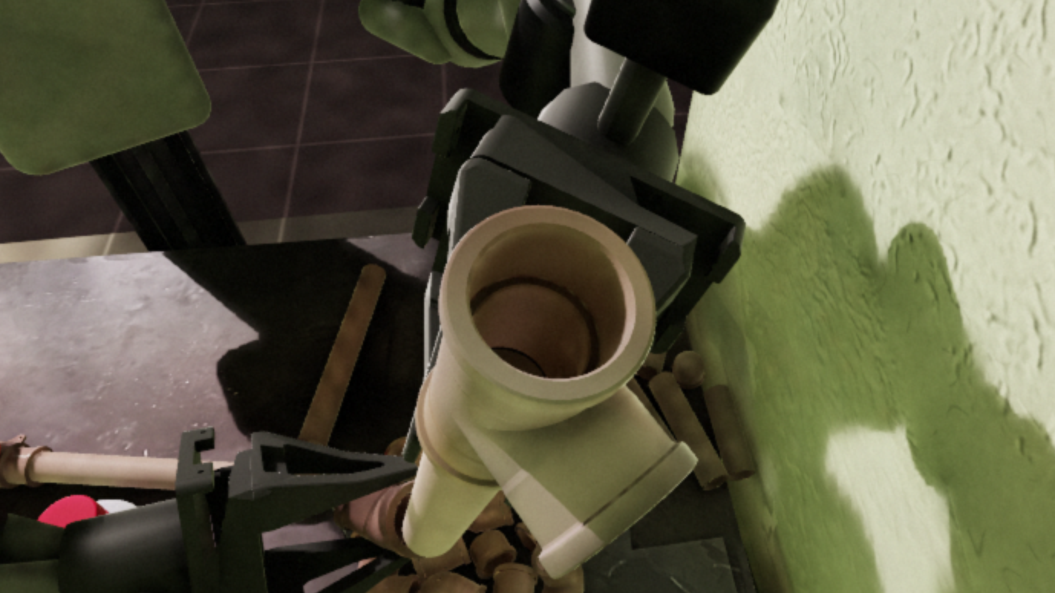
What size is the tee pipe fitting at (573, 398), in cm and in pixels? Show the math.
Real size ≈ 5.3 cm
Endpoints: (445, 269), (668, 493)
Size in the image = √((668 - 445)² + (493 - 269)²) = 316 px
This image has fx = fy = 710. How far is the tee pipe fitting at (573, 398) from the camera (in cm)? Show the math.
Distance from the camera = focal length · real size / size in the image = 710 · 5.3 / 316 = 11.9 cm
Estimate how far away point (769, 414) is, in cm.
60.6
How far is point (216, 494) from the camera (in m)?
0.334
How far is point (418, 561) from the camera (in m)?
0.568
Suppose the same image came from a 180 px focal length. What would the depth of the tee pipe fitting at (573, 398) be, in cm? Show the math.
Distance from the camera = focal length · real size / size in the image = 180 · 5.3 / 316 = 3.0 cm
